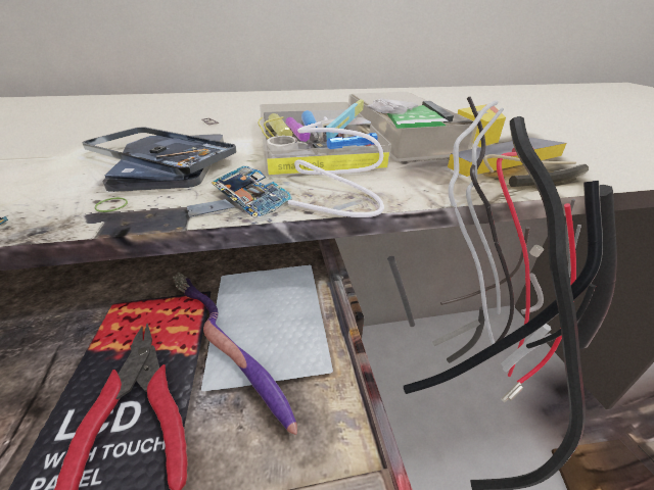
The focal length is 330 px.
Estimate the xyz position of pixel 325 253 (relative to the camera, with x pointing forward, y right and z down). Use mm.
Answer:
(383, -2, 10)

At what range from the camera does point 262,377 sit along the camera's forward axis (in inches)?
9.61

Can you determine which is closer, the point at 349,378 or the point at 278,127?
the point at 349,378

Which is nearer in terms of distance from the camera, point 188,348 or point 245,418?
point 245,418

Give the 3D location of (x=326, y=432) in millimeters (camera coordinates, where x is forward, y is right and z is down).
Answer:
(231, 0, 129)

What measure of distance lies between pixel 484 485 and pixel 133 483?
1.307 feet

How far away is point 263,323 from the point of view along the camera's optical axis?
11.89 inches

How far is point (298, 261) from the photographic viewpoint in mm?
387

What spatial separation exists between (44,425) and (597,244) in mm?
457

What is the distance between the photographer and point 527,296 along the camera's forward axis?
1.282 ft

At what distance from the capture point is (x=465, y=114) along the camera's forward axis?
47.7 cm

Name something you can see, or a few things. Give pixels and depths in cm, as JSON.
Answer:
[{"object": "purple brush", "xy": [212, 330], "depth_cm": 27.6}, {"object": "hanging black cable", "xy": [576, 427], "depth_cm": 31.9}]

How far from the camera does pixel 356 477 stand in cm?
20.2

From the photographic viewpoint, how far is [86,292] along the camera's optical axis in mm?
341

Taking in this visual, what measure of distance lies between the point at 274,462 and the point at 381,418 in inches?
2.98

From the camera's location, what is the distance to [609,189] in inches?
13.11

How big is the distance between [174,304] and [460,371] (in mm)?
316
